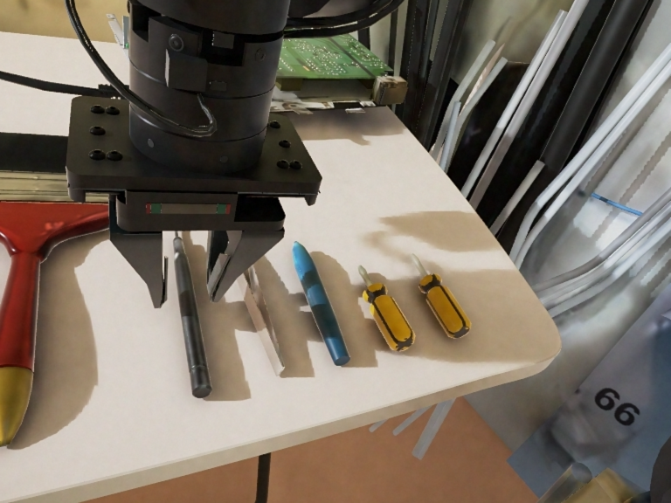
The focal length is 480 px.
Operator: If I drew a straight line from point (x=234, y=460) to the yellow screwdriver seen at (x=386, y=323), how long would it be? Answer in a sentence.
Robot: The 3D distance between point (x=234, y=460) and the yellow screwdriver seen at (x=386, y=323) comes to 11.6 centimetres.
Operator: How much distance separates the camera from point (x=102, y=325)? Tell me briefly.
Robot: Point (x=102, y=325) is at a depth of 26.5 centimetres.
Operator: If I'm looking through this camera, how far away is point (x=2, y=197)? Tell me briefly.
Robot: The depth at point (x=2, y=197) is 29.9 centimetres.
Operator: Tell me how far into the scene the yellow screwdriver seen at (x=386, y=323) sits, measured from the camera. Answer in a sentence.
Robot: Seen from the camera, the yellow screwdriver seen at (x=386, y=323) lies at a depth of 29.8 centimetres.
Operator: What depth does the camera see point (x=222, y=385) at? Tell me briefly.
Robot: The camera sees point (x=222, y=385) at a depth of 25.5 centimetres.
